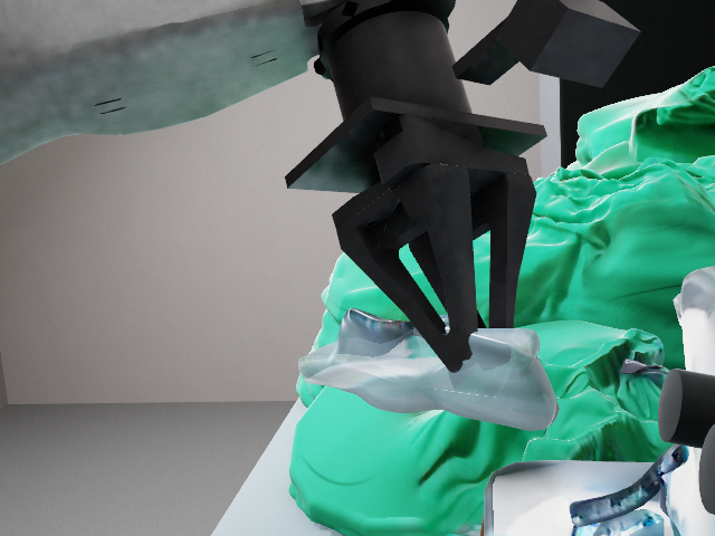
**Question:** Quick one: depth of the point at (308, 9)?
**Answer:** 35.4 cm

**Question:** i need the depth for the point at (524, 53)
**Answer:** 27.3 cm

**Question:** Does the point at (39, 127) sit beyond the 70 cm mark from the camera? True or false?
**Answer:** False

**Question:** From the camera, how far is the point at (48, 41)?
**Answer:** 32.4 cm

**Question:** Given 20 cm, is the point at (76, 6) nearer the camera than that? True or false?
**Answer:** False

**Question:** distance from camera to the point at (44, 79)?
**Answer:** 33.4 cm

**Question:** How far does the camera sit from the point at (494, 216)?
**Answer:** 33.0 cm

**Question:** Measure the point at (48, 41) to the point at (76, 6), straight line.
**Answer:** 1.9 cm

